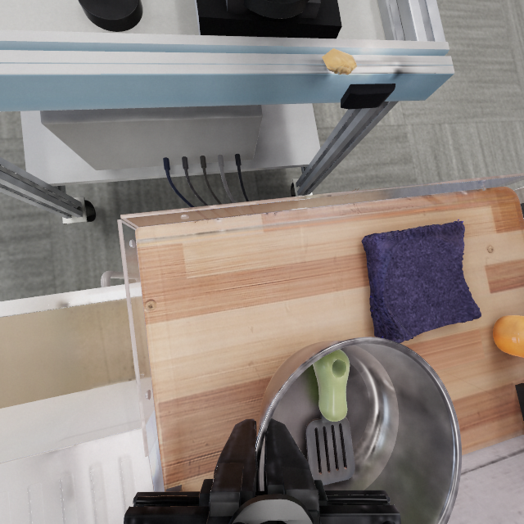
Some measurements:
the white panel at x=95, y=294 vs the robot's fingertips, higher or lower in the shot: higher
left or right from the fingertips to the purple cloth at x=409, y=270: right
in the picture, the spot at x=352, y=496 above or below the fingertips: below
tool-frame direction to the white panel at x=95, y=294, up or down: up
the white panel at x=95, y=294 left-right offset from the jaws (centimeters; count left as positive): +17.9
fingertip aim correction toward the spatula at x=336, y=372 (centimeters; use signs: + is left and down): [-5.0, -3.1]
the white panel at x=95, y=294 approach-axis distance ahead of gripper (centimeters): 10.6
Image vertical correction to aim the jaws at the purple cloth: up
